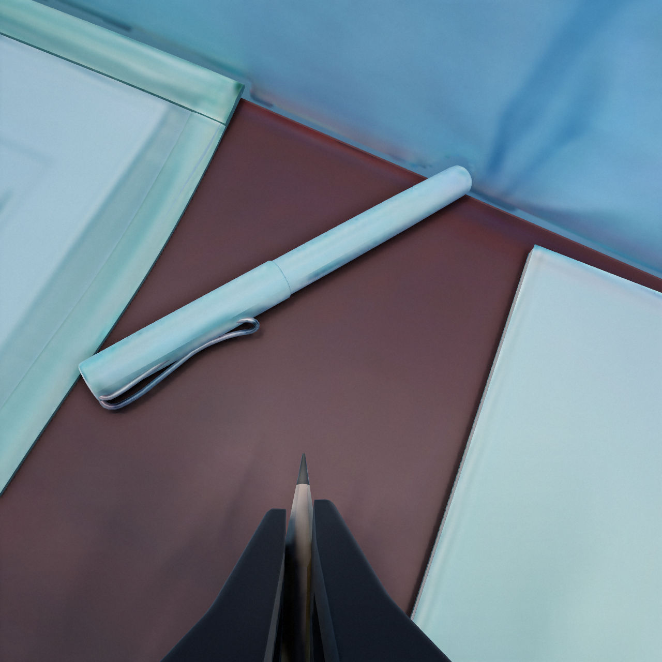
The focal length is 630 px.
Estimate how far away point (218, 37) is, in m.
0.223
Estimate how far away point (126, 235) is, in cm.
20.3
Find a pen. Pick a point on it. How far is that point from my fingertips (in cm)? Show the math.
Where the fingertips would meet: at (298, 531), depth ≈ 11.2 cm
Pen: at (387, 223), depth ≈ 20.0 cm
Forward = object depth - fingertip depth = 20.0 - 11.2 = 8.8 cm
Right of the fingertips ≈ 2.4 cm
Down from the fingertips ≈ -7.0 cm
Straight-line distance = sqrt(forward^2 + right^2 + down^2) = sqrt(8.8^2 + 2.4^2 + (-7.0)^2) = 11.5 cm
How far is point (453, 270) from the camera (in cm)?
20.7
